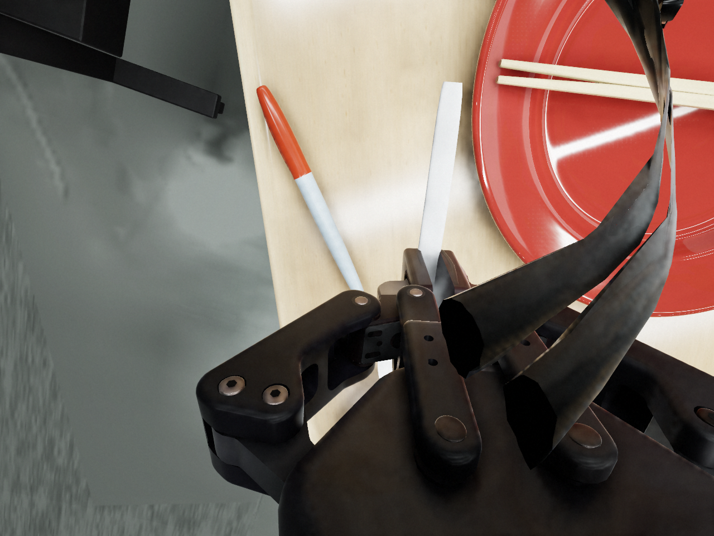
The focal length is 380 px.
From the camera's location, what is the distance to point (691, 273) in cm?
24.4

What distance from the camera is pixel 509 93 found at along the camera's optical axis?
0.209 meters

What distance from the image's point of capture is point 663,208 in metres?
0.246

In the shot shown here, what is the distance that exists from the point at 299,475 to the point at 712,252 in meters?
0.296

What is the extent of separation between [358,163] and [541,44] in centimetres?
11.6

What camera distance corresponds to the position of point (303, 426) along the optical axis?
8.5 cm

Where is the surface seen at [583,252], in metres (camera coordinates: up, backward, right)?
(0.001, -0.026, 0.015)

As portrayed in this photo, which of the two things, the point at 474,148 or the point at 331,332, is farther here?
the point at 474,148

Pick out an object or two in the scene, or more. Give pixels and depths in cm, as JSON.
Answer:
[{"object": "wooden chopsticks", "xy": [622, 90], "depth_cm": 20.3}, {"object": "marker", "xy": [335, 244], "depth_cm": 24.3}]

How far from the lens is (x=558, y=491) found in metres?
0.069

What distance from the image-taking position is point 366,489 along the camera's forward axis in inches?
2.60

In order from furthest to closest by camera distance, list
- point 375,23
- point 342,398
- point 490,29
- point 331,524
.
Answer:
point 342,398 → point 375,23 → point 490,29 → point 331,524

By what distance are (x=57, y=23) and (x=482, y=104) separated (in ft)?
2.492

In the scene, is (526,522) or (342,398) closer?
(526,522)

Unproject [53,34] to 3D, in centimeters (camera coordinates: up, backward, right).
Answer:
(44.5, -73.5, -57.9)

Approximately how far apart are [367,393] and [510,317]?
0.245 ft

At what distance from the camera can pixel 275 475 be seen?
0.074 m

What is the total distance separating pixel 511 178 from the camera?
0.222 meters
